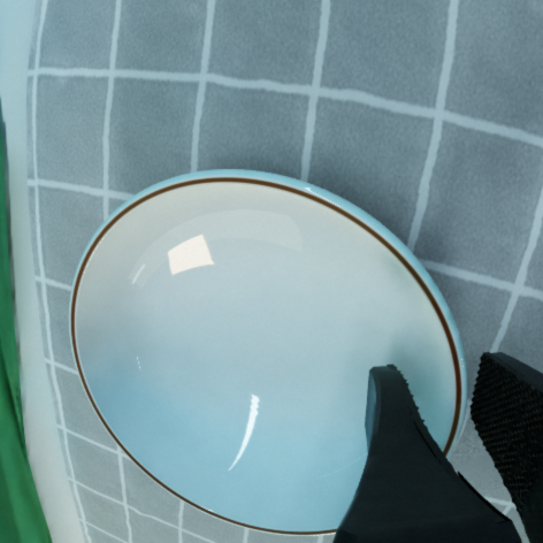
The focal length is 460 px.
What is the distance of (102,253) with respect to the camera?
13.5 cm

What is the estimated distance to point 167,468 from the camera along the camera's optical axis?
0.16 metres

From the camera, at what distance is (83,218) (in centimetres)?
18.1

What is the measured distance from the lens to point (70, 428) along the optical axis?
236 millimetres

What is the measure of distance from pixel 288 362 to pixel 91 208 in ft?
0.33

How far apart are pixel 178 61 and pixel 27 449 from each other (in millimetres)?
262

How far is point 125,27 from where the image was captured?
5.83 inches

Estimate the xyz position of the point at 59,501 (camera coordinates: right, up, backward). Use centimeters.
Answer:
(-15.1, -16.3, -27.8)

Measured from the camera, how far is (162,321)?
0.17 metres

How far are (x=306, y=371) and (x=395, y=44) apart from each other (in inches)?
4.51

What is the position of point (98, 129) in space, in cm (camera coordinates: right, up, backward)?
(-6.6, 5.5, -16.4)

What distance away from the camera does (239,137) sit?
0.491ft

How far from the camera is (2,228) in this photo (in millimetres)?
197

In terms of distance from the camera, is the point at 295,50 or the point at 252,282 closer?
the point at 295,50

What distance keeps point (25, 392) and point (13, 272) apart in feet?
0.26

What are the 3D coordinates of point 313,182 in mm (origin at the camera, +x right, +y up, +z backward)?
(14, 29, -148)

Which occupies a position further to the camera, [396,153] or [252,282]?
[252,282]

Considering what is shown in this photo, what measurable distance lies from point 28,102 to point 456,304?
0.606 ft

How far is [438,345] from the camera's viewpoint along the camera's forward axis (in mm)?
120

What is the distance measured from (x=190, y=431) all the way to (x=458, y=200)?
13.0 centimetres
